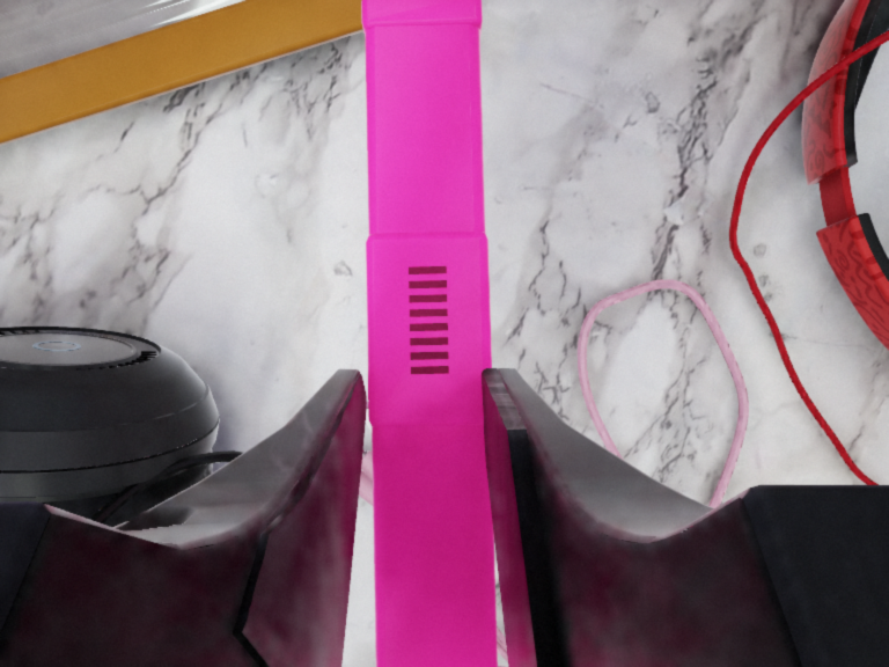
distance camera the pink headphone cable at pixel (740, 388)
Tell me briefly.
About 27.9 cm.
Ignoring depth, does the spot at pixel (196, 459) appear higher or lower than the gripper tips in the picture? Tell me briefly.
The spot at pixel (196, 459) is lower in the picture.
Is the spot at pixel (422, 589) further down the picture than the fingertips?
Yes.
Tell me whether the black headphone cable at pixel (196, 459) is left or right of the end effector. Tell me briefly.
For the black headphone cable at pixel (196, 459), it's left.
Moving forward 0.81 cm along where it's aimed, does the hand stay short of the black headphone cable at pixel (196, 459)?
Yes
